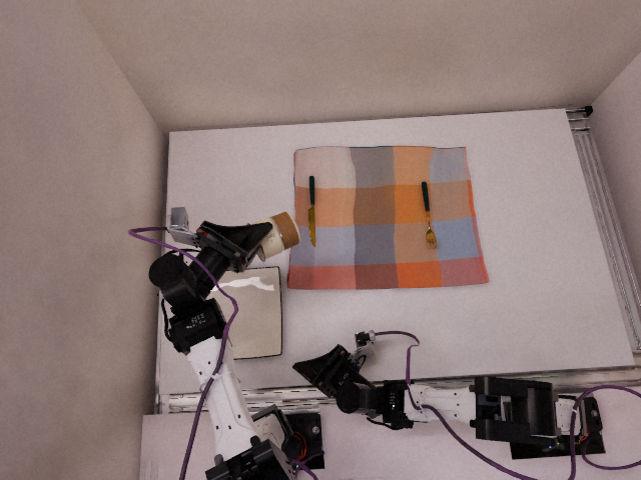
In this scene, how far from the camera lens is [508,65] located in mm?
1121

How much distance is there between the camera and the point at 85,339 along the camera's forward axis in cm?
82.4

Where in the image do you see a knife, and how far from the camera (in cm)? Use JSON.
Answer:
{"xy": [311, 234], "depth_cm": 117.8}

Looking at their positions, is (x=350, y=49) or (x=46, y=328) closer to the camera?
(x=46, y=328)

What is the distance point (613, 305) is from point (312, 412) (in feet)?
2.490

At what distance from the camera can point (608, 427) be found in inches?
39.89

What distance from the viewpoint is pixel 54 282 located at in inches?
29.24

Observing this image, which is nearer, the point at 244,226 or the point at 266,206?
the point at 244,226

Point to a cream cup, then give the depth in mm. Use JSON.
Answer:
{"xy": [275, 238], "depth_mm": 842}

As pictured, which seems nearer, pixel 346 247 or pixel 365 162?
pixel 346 247

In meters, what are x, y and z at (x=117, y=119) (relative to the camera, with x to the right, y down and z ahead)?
(-0.447, -0.266, 1.017)

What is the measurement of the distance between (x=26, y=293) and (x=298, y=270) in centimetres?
60.4

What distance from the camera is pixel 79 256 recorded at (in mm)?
823

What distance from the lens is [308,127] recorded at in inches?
50.68

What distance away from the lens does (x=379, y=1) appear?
0.913 metres

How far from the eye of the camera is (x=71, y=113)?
0.827m

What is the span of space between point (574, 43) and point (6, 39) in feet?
3.691

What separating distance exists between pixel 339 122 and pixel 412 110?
0.669ft

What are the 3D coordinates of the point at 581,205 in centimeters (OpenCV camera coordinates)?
(67.4, -8.9, 119.2)
